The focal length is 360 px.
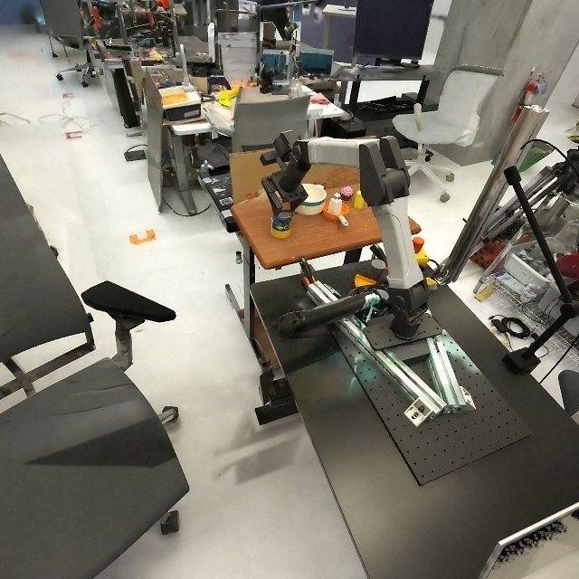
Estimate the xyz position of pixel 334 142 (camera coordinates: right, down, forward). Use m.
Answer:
(0.102, -0.335, 0.829)

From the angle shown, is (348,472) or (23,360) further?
(23,360)

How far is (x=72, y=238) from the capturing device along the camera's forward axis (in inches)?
90.04

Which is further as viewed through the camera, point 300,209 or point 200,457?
point 200,457

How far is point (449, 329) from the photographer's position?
3.344 ft

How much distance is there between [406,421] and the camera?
80.6 centimetres

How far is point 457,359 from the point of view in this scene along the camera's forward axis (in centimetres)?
93.4

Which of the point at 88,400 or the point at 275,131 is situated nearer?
the point at 88,400

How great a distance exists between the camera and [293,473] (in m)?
1.383

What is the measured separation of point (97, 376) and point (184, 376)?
610 mm

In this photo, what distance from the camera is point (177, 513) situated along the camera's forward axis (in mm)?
1223

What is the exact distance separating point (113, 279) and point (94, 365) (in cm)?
110.0

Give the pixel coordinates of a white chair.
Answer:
(413, 136)

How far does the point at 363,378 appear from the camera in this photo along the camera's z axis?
34.44 inches

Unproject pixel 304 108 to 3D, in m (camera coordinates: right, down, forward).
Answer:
(0.088, -1.069, 2.143)

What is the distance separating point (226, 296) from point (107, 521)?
129.7 centimetres

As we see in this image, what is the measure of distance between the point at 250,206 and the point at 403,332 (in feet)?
2.365

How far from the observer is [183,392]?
1.591 m
